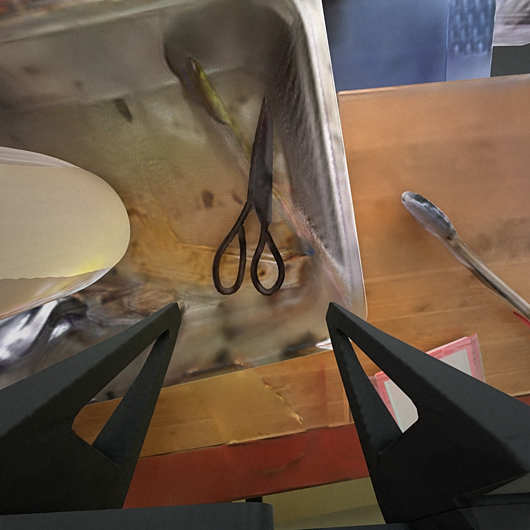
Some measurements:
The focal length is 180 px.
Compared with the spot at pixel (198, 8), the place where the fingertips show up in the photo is lower.
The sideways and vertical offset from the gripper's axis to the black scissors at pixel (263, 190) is 0.008 m right and 0.052 m up.
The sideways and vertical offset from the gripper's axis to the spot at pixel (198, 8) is 0.036 m left and 0.169 m up.
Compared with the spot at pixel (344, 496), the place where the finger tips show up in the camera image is higher.
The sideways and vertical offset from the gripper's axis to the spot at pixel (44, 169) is 0.149 m left and 0.072 m up.
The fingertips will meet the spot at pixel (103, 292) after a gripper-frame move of 0.168 m left, 0.047 m down and 0.080 m forward.
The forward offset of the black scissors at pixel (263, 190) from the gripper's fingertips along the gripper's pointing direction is 0.113 m.
